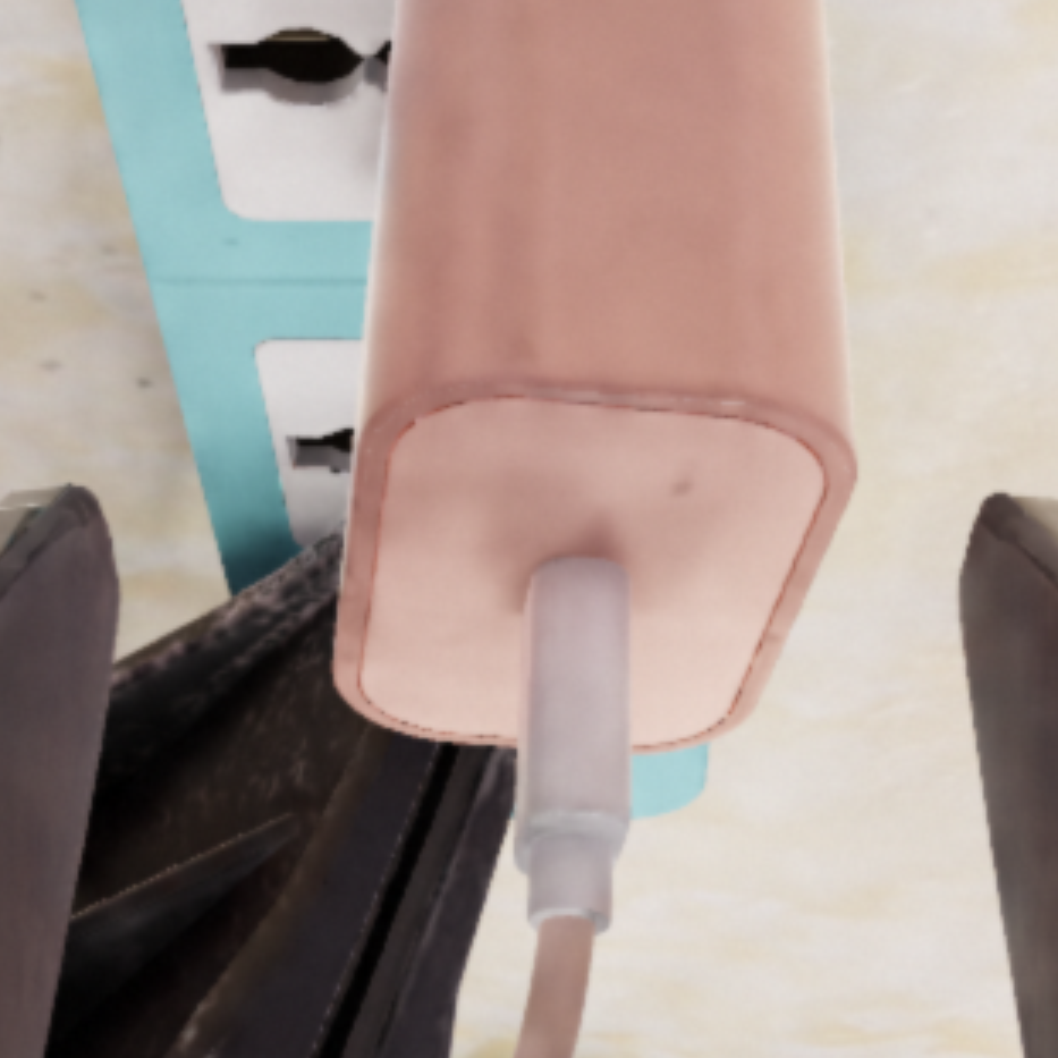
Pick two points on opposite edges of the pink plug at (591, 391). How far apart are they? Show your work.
True size ≈ 2.7 cm
Edge pixels: (361, 370), (853, 415)
Size in pixels = sqrt((853 - 361)^2 + (415 - 370)^2) = 494 px
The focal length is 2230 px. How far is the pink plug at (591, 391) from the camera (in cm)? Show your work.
Distance = focal length * true size / size in pixels = 2230 * 2.7 / 494 = 12.2 cm
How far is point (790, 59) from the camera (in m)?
0.133
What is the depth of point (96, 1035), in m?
0.198
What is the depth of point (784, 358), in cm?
11.9
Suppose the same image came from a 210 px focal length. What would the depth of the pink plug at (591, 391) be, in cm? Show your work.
Distance = focal length * true size / size in pixels = 210 * 2.7 / 494 = 1.1 cm
